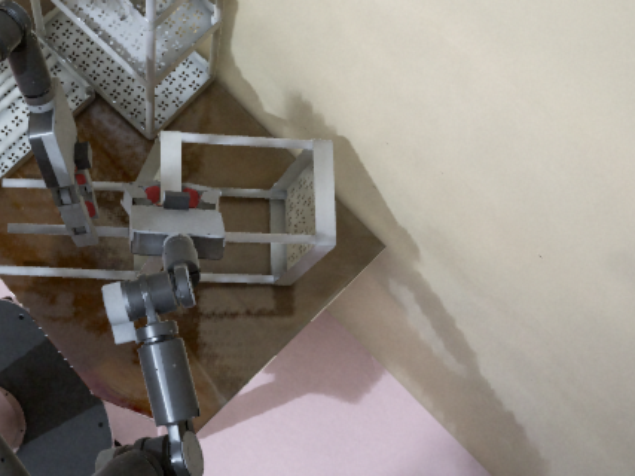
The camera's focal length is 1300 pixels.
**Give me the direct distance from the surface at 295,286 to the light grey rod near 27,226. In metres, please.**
0.62 metres

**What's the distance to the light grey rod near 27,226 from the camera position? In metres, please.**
2.10 metres

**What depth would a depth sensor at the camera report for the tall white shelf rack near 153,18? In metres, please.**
2.02 metres

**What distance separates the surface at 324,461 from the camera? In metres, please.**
3.20 metres

